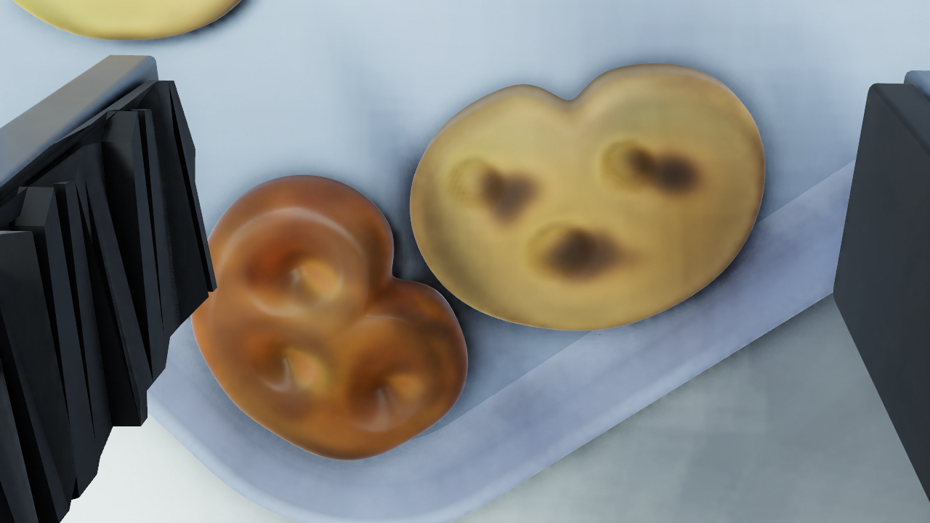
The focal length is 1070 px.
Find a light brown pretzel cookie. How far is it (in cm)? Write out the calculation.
Pixel: (662, 203)
Opposite edges: (413, 232), (765, 171)
Size in pixels = √((765 − 413)² + (232 − 171)²) = 357 px
True size ≈ 4.9 cm
Distance from the camera = focal length × true size / size in pixels = 1070 × 4.9 / 357 = 14.7 cm
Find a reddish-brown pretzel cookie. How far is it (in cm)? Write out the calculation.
Pixel: (309, 336)
Opposite edges: (231, 204), (406, 442)
Size in pixels = √((406 − 231)² + (442 − 204)²) = 295 px
True size ≈ 4.6 cm
Distance from the camera = focal length × true size / size in pixels = 1070 × 4.6 / 295 = 16.7 cm
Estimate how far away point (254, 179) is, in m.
0.160
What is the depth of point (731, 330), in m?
0.154
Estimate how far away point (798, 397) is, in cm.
17.5
